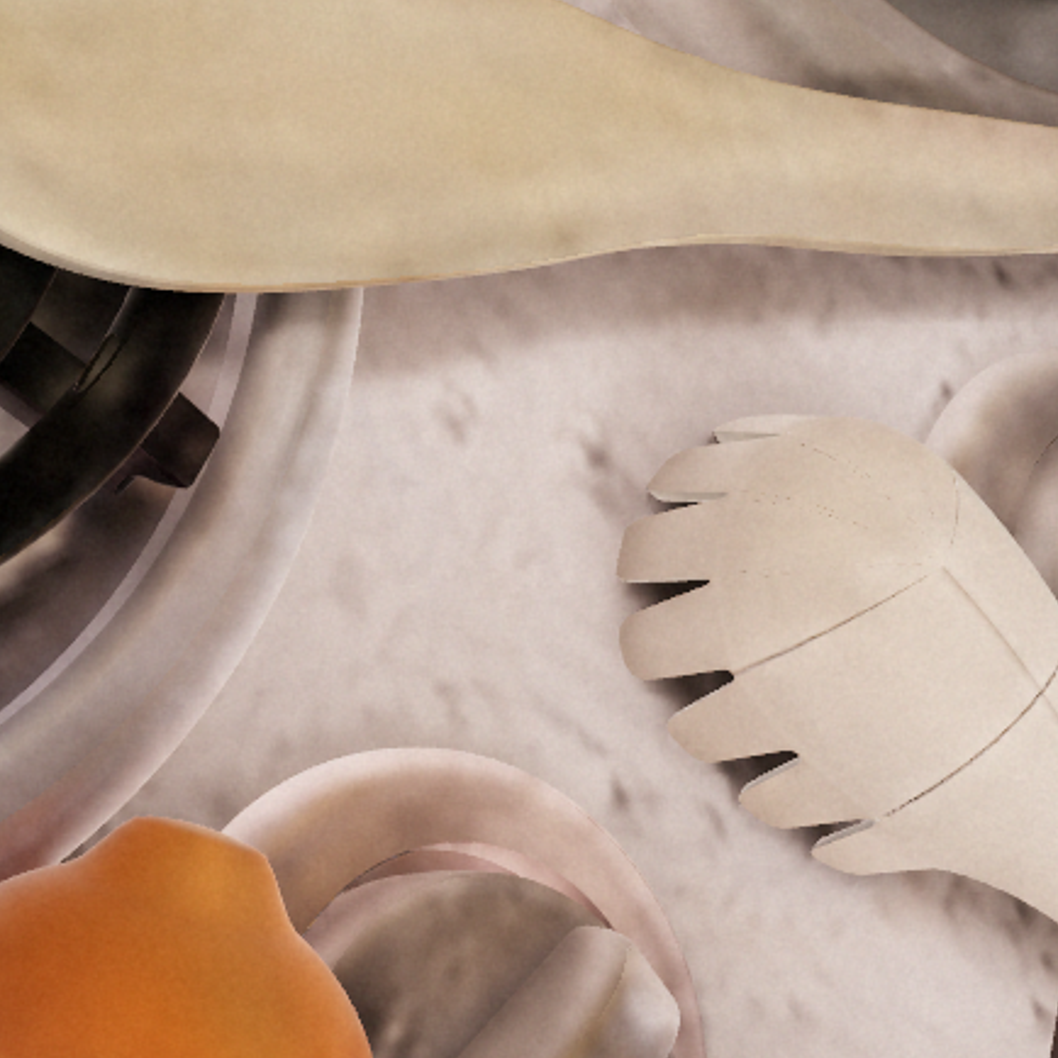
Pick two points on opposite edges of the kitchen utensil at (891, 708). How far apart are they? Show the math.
Real size ≈ 4.8 cm
Edge pixels: (717, 443), (1014, 896)
Size in the image = √((1014 - 717)² + (896 - 443)²) = 542 px
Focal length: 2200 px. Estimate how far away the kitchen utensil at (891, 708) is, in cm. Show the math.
Distance from the camera = focal length × real size / size in the image = 2200 × 4.8 / 542 = 19.5 cm
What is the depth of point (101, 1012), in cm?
13.1
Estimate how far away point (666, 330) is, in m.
0.20
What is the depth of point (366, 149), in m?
0.17
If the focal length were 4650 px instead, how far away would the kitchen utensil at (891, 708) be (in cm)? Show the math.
Distance from the camera = focal length × real size / size in the image = 4650 × 4.8 / 542 = 41.2 cm
